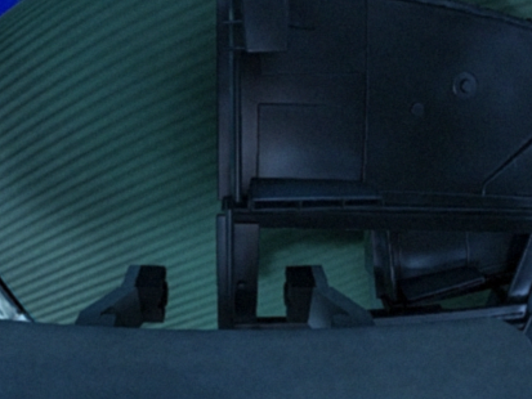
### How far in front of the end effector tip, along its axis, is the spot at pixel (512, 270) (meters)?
0.006 m.

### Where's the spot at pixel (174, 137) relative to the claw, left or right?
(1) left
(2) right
(1) left

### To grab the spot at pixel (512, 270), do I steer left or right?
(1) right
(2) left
(1) right

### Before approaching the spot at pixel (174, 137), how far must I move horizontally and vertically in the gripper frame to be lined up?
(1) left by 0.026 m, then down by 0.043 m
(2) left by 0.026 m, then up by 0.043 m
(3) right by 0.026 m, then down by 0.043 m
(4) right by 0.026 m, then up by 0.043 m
(2) left by 0.026 m, then up by 0.043 m

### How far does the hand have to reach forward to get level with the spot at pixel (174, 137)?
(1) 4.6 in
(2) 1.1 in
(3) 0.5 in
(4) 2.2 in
(4) 2.2 in

